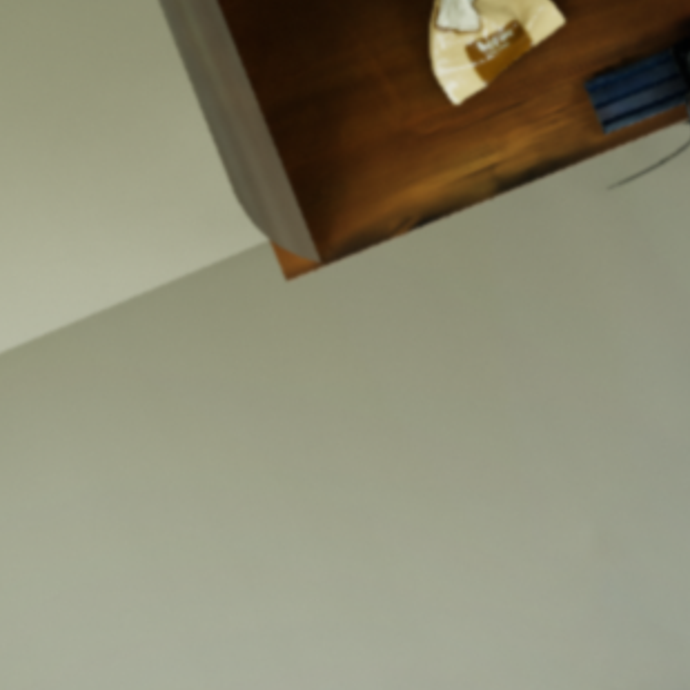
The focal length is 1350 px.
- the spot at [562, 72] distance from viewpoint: 1.47 meters
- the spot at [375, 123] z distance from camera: 1.49 meters
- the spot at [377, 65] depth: 1.49 meters
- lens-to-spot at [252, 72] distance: 1.51 meters
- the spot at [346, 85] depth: 1.50 meters
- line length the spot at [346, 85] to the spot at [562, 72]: 0.24 meters
